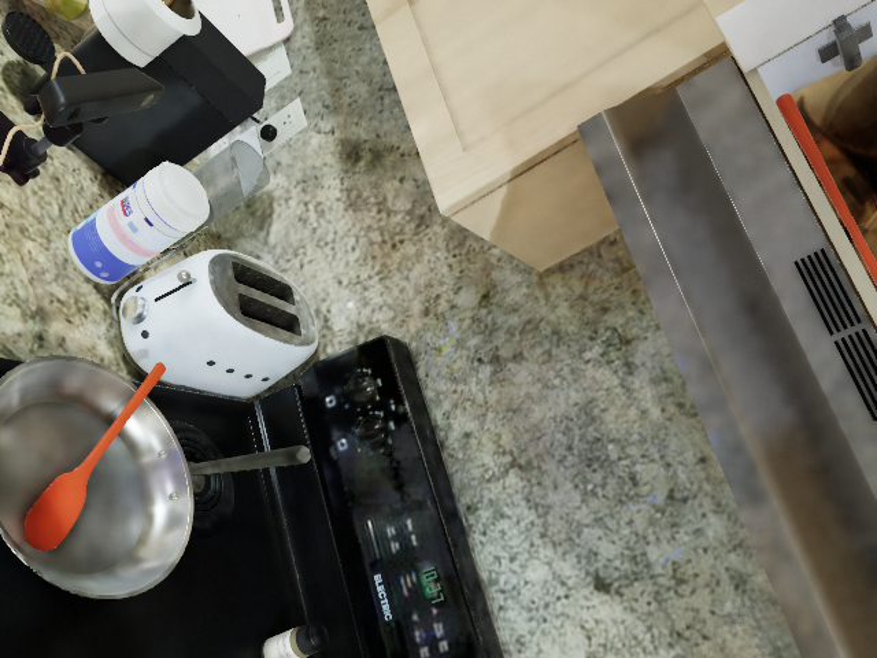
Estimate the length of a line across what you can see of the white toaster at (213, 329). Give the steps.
True size ≈ 29.5 cm
Opposite edges: (137, 368), (299, 287)
Size in the image = √((299 - 137)² + (368 - 287)²) = 181 px
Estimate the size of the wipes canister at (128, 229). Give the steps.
True size ≈ 22.9 cm
Opposite edges: (76, 264), (199, 182)
Size in the image = √((199 - 76)² + (264 - 182)²) = 148 px
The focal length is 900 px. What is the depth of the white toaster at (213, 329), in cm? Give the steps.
Distance = focal length × true size / size in the image = 900 × 29.5 / 181 = 146.7 cm
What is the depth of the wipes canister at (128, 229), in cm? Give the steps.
Distance = focal length × true size / size in the image = 900 × 22.9 / 148 = 139.3 cm
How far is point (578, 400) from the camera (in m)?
1.290
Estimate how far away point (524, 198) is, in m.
1.146
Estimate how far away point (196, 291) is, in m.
1.324
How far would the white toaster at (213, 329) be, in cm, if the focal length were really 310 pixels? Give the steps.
Distance = focal length × true size / size in the image = 310 × 29.5 / 181 = 50.5 cm
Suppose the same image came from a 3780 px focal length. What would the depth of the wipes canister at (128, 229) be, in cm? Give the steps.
Distance = focal length × true size / size in the image = 3780 × 22.9 / 148 = 584.9 cm
